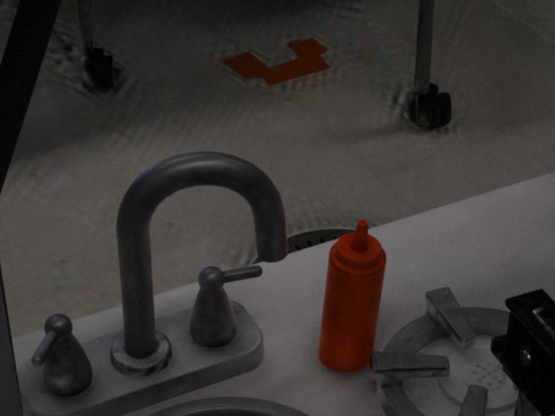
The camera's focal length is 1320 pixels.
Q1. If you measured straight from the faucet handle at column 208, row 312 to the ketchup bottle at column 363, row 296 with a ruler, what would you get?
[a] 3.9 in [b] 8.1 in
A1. a

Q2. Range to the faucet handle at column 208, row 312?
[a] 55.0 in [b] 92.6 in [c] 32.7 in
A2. c

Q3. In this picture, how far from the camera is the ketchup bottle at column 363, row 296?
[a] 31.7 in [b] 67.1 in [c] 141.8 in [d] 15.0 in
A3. a

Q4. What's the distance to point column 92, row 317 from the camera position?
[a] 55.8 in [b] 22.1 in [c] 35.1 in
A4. c

